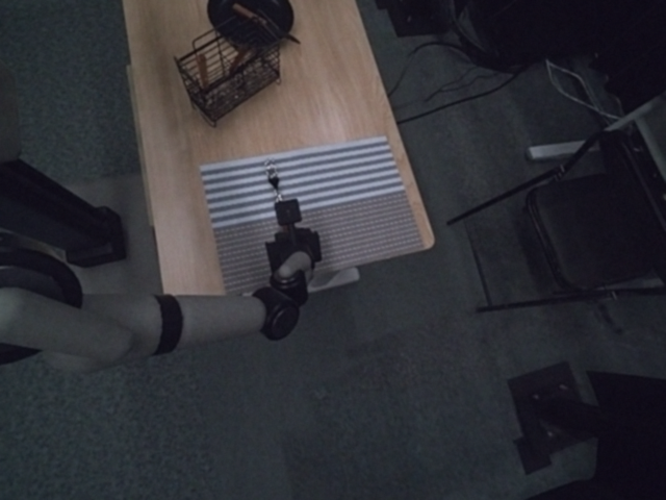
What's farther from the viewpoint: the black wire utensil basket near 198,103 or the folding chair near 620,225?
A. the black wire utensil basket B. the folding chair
B
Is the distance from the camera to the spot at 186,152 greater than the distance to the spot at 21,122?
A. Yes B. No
B
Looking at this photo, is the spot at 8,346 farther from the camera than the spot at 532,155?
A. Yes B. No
B
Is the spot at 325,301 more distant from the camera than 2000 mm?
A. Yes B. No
B
